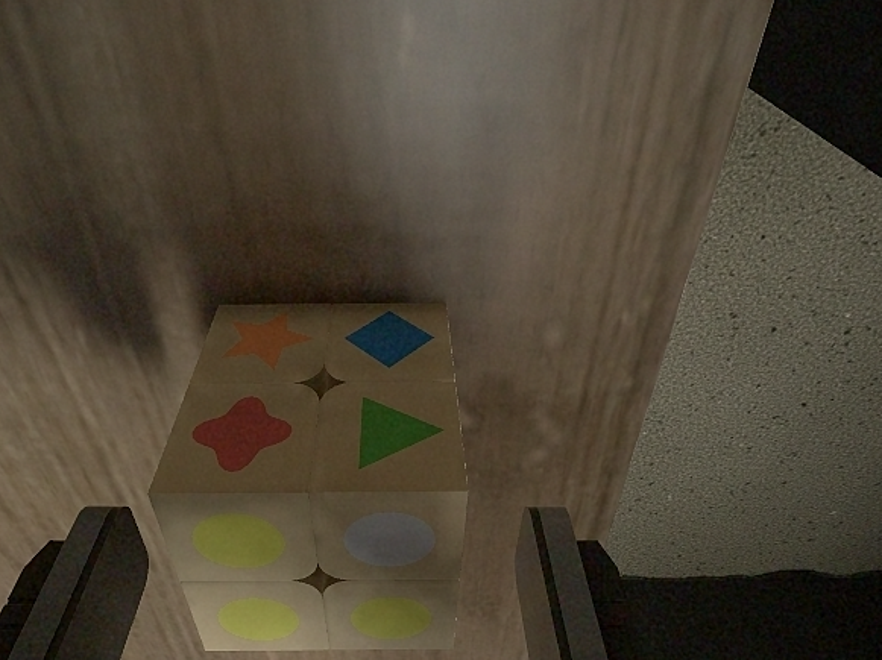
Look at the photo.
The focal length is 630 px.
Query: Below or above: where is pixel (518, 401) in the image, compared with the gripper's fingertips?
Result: Pixel (518, 401) appears above the gripper's fingertips in the image.
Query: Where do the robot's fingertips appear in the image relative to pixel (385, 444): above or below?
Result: In the image, the robot's fingertips are below pixel (385, 444).
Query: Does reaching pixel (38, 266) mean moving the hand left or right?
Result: Left, judging by the image.
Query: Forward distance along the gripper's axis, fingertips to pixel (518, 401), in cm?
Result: Roughly 3.9 centimetres.
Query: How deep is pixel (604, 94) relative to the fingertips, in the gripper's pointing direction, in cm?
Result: 3.9 centimetres along the approach axis.
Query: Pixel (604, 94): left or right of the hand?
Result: Right, as far as I can tell.
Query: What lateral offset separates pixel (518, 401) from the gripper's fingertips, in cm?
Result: That's 4.2 centimetres right.
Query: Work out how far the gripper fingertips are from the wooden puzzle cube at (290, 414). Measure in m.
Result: Estimated at 0.025 metres.
